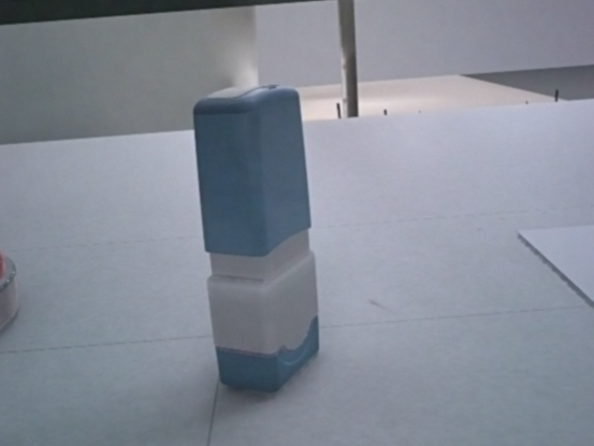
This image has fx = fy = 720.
the depth at the surface at (259, 92)? [cm] Just the number. 13.8
How far is the surface at (248, 236) from where the picture was taken? [cm] Just the number. 14.0
depth of the surface at (313, 321)
[cm] Just the number. 16.2
What distance separates the surface at (257, 91) from the camera? [cm] Just the number. 13.8
Find the distance between the surface at (248, 365) and the camera. [cm] Just the number. 14.8
What depth would a depth sensor at the camera report for the surface at (223, 354)? [cm] Just the number. 15.0
what is distance of the surface at (236, 359) to the camera
[cm] Just the number. 14.9
